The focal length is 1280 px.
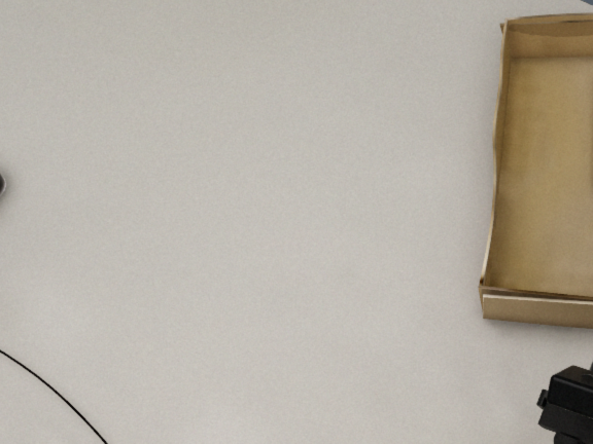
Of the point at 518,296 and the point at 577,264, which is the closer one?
the point at 518,296

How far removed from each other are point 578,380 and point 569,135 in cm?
47.7

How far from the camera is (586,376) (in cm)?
92.9

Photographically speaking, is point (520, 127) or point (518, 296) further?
point (520, 127)

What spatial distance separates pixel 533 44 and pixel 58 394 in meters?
0.625

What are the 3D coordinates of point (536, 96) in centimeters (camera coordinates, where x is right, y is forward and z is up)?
(25.8, 137.5, 13.6)

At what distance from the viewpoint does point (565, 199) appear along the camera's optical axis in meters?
1.304

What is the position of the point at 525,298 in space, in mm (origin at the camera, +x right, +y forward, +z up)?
(212, 1185, -71)

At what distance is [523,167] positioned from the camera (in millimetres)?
1333

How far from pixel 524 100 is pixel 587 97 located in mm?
66

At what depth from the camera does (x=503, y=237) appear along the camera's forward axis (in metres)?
1.296

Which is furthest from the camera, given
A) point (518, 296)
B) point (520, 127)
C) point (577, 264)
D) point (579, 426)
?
point (520, 127)

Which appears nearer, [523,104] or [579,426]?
[579,426]

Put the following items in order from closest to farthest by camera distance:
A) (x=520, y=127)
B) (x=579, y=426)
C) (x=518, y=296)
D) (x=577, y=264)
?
1. (x=579, y=426)
2. (x=518, y=296)
3. (x=577, y=264)
4. (x=520, y=127)

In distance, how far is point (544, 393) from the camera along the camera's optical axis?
100.4 centimetres

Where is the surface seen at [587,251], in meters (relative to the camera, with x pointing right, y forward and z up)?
(0.289, 1.270, -0.029)

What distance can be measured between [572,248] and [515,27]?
0.823 ft

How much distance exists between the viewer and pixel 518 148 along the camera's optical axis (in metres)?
1.346

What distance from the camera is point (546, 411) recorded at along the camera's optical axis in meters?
0.997

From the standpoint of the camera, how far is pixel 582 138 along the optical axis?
1337 millimetres

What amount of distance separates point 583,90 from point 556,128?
56 mm

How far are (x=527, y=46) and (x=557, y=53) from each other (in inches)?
1.35

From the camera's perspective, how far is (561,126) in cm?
134.9
